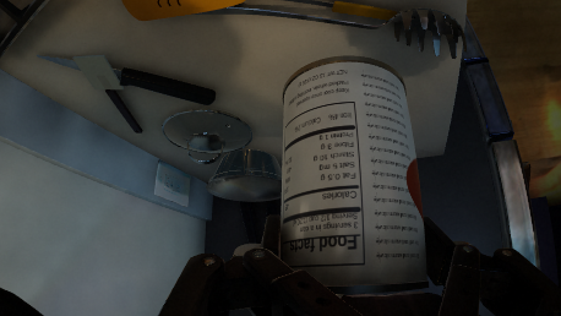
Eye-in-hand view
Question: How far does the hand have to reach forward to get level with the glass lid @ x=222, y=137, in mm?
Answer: Approx. 386mm.

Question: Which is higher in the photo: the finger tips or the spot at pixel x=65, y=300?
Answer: In the photo, the finger tips appear higher than the spot at pixel x=65, y=300.

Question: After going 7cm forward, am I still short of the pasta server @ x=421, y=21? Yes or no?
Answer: yes

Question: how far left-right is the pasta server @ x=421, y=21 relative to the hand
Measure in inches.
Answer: My estimate is 4.0in right.

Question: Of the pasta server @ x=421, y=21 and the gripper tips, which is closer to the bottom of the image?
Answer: The gripper tips are nearer the bottom of the image than the pasta server @ x=421, y=21.

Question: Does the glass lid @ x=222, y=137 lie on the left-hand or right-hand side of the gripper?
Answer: Left!

